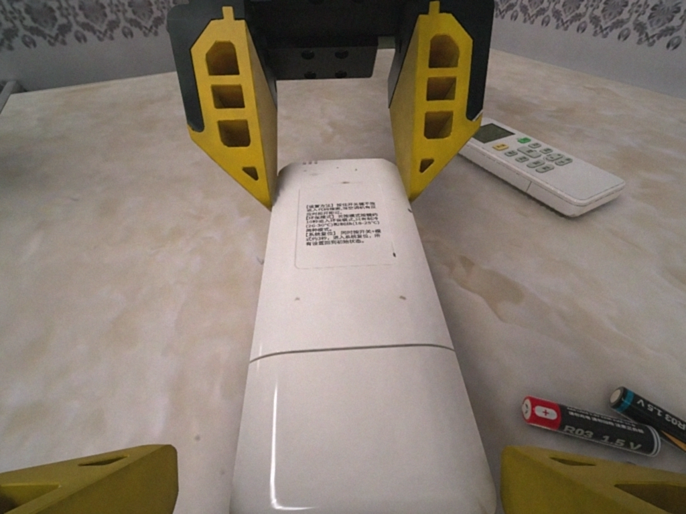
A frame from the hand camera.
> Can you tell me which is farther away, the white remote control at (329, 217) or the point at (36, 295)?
point at (36, 295)
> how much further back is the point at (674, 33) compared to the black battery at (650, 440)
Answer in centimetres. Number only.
27.7
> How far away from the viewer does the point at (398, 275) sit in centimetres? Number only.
9.2
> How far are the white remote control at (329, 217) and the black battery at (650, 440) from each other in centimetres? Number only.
13.6
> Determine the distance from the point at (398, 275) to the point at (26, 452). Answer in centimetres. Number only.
15.2
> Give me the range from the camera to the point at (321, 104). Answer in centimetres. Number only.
35.9
